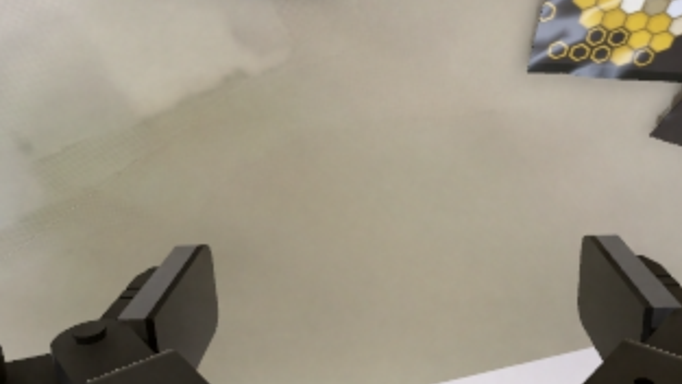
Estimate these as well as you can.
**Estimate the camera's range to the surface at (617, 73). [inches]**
9.3 inches

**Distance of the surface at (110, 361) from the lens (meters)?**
0.102 meters

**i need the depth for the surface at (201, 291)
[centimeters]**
14.4 centimeters

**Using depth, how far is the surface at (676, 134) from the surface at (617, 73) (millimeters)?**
41 millimeters

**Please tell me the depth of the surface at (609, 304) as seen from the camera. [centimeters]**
12.7 centimeters

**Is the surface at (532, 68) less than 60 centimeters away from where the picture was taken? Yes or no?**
Yes

